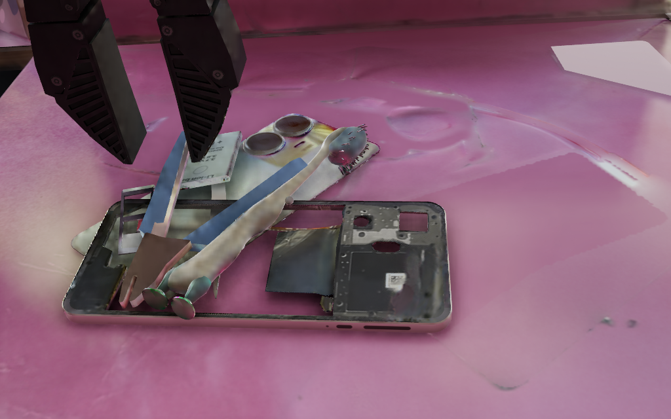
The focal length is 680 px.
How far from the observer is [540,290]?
11.59 inches

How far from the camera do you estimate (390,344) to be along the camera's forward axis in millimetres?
273

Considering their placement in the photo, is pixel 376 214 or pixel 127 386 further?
pixel 376 214

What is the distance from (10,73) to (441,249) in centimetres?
92.5

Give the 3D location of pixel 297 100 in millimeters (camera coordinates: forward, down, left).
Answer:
(454, -73, 25)

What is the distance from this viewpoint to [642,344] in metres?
0.27

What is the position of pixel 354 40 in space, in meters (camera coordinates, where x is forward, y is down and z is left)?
(0.533, -0.132, -0.015)

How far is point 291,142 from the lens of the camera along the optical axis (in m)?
0.40

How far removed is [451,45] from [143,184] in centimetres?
26.3

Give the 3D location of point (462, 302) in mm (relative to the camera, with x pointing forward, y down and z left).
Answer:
(291, 40, -55)

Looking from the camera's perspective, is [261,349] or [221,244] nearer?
[261,349]

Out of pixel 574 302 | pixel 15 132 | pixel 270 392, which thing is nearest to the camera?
pixel 270 392

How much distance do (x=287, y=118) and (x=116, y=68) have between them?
0.13m

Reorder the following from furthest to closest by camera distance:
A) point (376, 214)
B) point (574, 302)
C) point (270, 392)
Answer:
point (376, 214), point (574, 302), point (270, 392)

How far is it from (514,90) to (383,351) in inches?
9.68

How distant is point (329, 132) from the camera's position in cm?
41.1

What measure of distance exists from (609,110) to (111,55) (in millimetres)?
294

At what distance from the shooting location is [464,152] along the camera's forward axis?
1.279 feet

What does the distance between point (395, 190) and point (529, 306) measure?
104 mm

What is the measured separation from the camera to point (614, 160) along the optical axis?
1.233ft

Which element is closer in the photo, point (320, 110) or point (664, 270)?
point (664, 270)

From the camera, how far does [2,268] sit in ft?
1.06

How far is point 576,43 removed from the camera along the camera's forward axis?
0.51m
